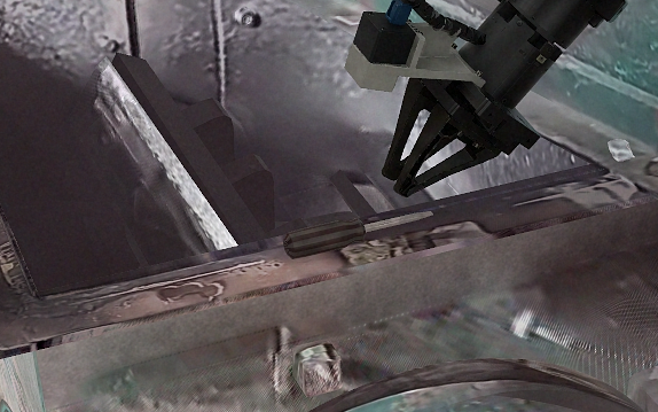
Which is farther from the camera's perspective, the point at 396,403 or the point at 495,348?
the point at 495,348

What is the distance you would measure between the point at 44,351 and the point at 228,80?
71.4 centimetres

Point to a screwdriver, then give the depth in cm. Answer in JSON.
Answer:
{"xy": [296, 246], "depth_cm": 111.6}

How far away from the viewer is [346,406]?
111.6cm

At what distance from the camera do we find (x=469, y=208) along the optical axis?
1.19 meters

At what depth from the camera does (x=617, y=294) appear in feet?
4.17

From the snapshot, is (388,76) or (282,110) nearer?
(388,76)

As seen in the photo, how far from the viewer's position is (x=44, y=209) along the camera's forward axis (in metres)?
1.75

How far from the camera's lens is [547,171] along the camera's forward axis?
1541mm

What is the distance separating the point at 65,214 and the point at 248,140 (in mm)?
229

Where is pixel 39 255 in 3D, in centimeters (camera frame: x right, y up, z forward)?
(-33.5, -5.7, 177.8)

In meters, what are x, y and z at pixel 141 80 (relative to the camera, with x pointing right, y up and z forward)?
(-0.199, 0.132, 1.627)

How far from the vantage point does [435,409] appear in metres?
1.10

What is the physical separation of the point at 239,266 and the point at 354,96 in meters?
0.74

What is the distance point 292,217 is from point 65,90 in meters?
0.35

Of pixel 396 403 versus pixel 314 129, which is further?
pixel 314 129

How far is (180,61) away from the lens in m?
1.73

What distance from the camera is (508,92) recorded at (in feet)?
3.53
